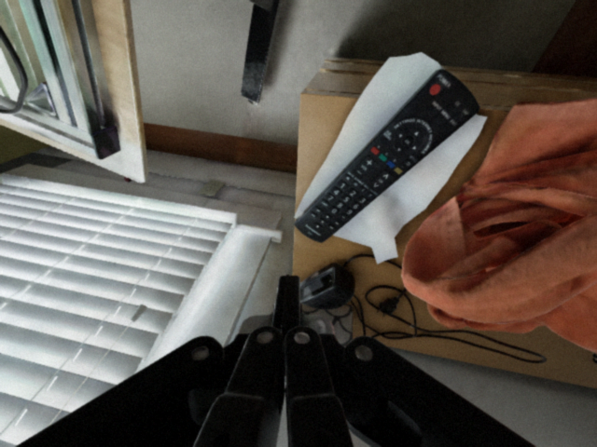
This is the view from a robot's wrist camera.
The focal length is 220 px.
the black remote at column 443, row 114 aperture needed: 49 millimetres.
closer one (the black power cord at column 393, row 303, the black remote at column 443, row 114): The black remote.
